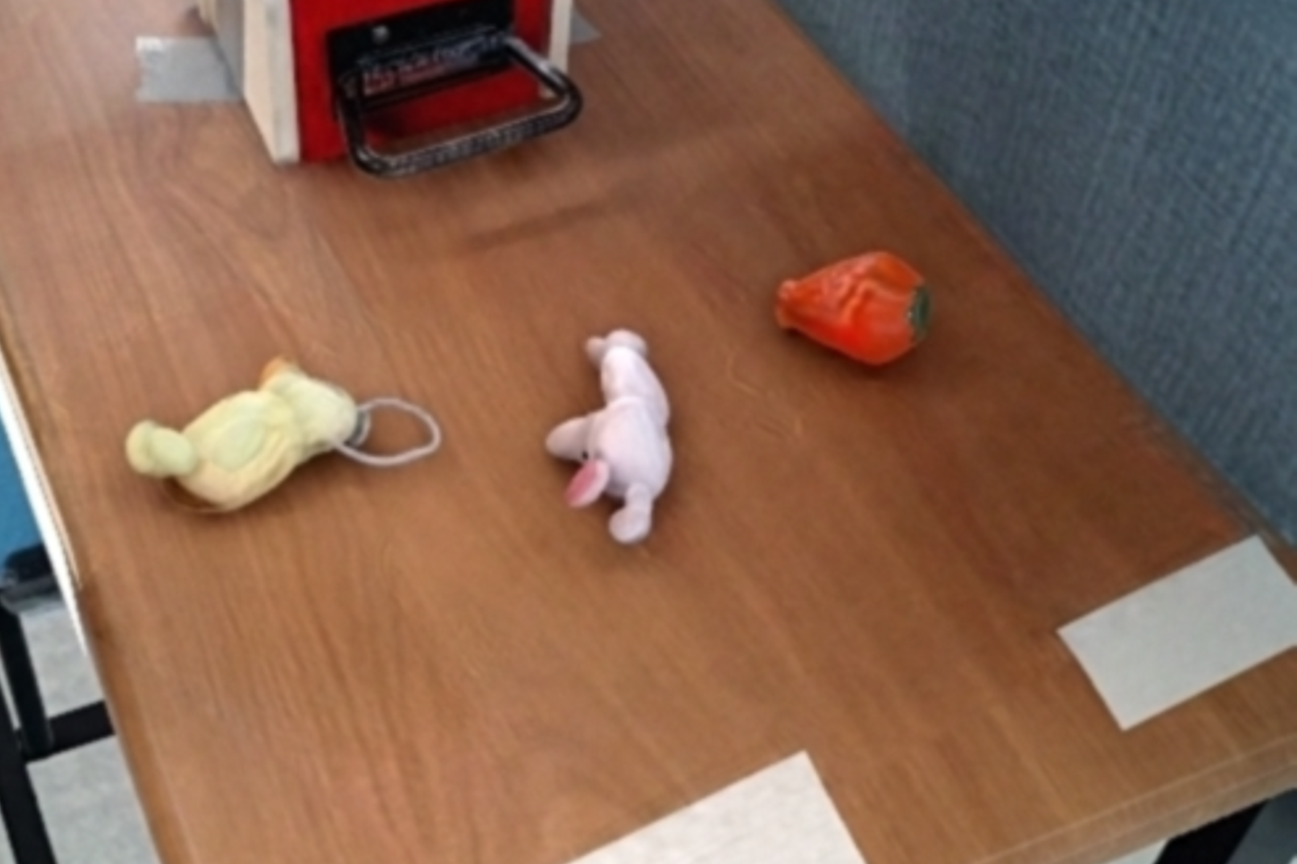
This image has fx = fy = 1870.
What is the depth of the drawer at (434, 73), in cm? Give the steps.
Actual span ~ 10.8 cm
Opposite edges: (294, 83), (556, 66)
Span in the image = sqrt((556 - 294)**2 + (83 - 66)**2) = 263 px
Distance = focal length * actual span / span in the image = 1870 * 10.8 / 263 = 76.8 cm
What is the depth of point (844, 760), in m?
0.601
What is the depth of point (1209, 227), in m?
0.664
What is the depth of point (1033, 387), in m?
0.714
